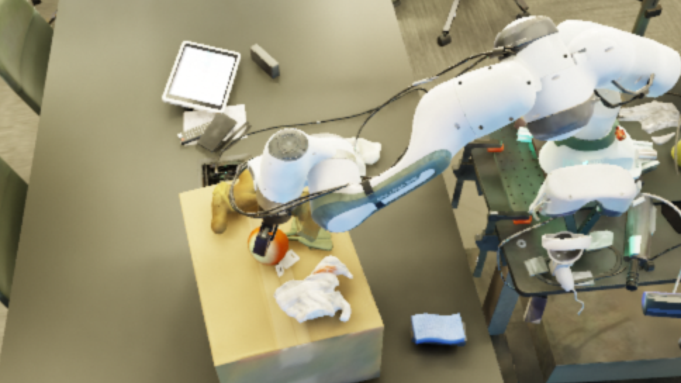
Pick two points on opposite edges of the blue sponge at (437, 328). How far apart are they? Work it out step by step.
True size ≈ 11.5 cm
Edge pixels: (412, 328), (462, 328)
Size in the image = 462 − 412 = 50 px
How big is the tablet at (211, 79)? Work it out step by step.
True size ≈ 19.5 cm
Edge pixels: (173, 70), (232, 85)
Size in the image = √((232 − 173)² + (85 − 70)²) = 61 px
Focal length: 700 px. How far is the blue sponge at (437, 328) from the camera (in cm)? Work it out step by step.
Depth = focal length × true size ÷ size in the image = 700 × 11.5 ÷ 50 = 161.0 cm
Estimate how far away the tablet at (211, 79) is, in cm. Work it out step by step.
Depth = focal length × true size ÷ size in the image = 700 × 19.5 ÷ 61 = 223.8 cm
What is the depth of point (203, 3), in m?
2.55
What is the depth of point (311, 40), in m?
2.37
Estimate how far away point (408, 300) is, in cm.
174.8
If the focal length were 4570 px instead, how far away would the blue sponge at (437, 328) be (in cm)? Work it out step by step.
Depth = focal length × true size ÷ size in the image = 4570 × 11.5 ÷ 50 = 1051.1 cm
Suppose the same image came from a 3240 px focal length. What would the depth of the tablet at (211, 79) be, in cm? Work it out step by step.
Depth = focal length × true size ÷ size in the image = 3240 × 19.5 ÷ 61 = 1035.7 cm
